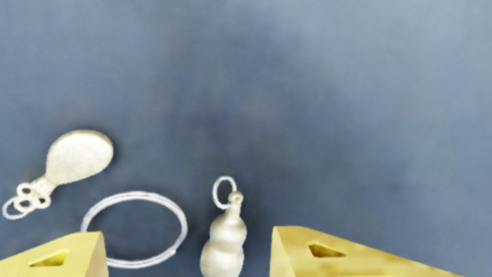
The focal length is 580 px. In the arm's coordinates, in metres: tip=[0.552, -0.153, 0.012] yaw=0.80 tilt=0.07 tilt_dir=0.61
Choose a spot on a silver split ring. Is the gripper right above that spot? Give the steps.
Silver split ring: at (127, 263)
Where the gripper would land: (171, 104)
Error right in the image ≈ -0.015 m
Error up in the image ≈ -0.049 m
Image right, in the arm's axes = (cos(yaw), sin(yaw)) = (cos(0.80), sin(0.80)) = (0.697, 0.717)
Image up, in the arm's axes = (-sin(yaw), cos(yaw)) = (-0.717, 0.697)
Move = error right × image right + error up × image up = -0.015 × (0.697, 0.717) + (-0.049) × (-0.717, 0.697) = (0.025, -0.045) m
New position = tip + move = (0.552, -0.153) + (0.025, -0.045) = (0.577, -0.198) m
Distance to move = √(0.025² + (-0.045)²) = 0.051 m
Lined up (within 0.02 m)? 0.051 ≥ 0.02, so no
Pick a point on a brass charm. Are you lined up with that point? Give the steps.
Brass charm: at (91, 149)
Where the gripper would land: (171, 104)
Error right in the image ≈ -0.020 m
Error up in the image ≈ -0.008 m
Image right, in the arm's axes = (cos(yaw), sin(yaw)) = (cos(0.80), sin(0.80)) = (0.697, 0.717)
Image up, in the arm's axes = (-sin(yaw), cos(yaw)) = (-0.717, 0.697)
Move = error right × image right + error up × image up = -0.020 × (0.697, 0.717) + (-0.008) × (-0.717, 0.697) = (-0.008, -0.020) m
New position = tip + move = (0.552, -0.153) + (-0.008, -0.020) = (0.544, -0.173) m
Distance to move = √((-0.008)² + (-0.020)²) = 0.022 m
Lined up (within 0.02 m)? 0.022 ≥ 0.02, so no
